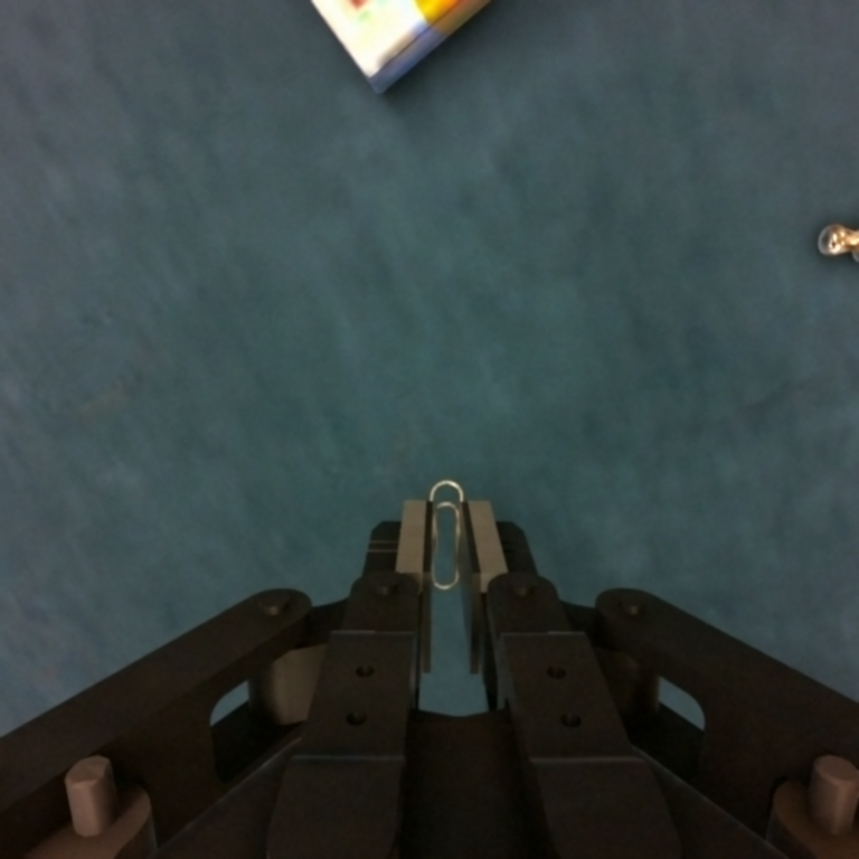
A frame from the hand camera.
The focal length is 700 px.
gripper advance to level with the metal bead chain @ (836, 238): 53 millimetres
left/right shift for the metal bead chain @ (836, 238): 107 millimetres to the right
wrist frame vert delta from the gripper axis to the metal bead chain @ (836, 238): 68 millimetres up
